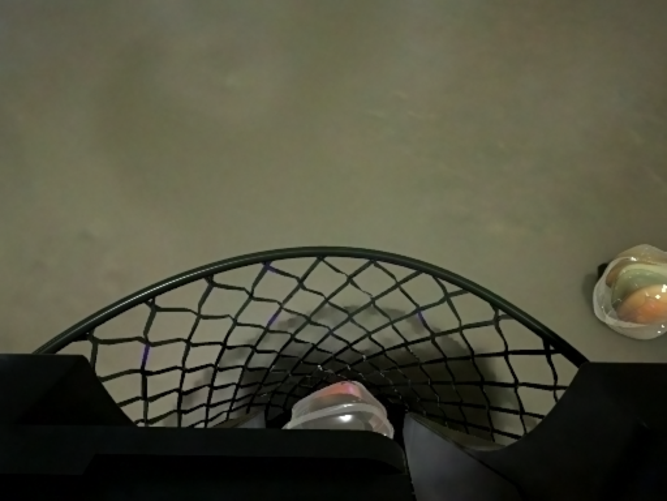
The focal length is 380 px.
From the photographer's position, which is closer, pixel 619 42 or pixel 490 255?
pixel 490 255

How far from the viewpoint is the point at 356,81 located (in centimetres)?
26.3

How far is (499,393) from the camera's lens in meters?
0.176

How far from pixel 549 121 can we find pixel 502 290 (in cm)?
12.6

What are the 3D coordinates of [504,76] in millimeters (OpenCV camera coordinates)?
(120, -121, 264)

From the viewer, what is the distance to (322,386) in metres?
0.178

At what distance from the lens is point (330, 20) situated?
0.291 metres

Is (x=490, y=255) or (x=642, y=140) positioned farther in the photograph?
(x=642, y=140)

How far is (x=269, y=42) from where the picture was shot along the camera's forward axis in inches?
11.06

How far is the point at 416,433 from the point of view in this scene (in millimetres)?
128

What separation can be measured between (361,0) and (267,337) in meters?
0.273

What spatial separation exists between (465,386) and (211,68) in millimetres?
261

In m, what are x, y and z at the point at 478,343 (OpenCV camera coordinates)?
(0.071, 0.046, 0.186)

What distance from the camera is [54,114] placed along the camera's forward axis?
0.827 feet

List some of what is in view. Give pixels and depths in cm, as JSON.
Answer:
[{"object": "black basket", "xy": [89, 324], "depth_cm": 8.0}]

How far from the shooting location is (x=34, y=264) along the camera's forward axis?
0.674 ft

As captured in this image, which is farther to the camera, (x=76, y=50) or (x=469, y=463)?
(x=76, y=50)

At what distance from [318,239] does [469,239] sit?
84 millimetres
